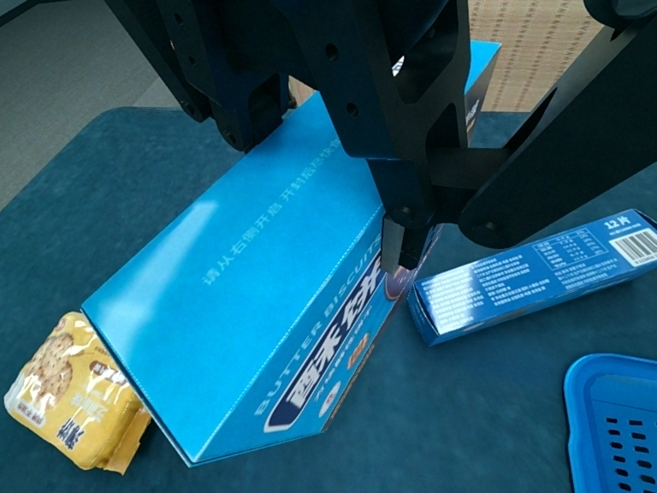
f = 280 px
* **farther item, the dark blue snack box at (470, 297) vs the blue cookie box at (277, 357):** dark blue snack box
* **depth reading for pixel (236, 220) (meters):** 0.081
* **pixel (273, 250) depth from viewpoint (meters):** 0.072
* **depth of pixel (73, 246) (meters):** 0.384
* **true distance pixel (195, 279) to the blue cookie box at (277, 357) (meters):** 0.030
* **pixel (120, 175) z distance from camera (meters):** 0.450
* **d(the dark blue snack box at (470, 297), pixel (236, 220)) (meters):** 0.207
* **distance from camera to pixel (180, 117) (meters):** 0.514
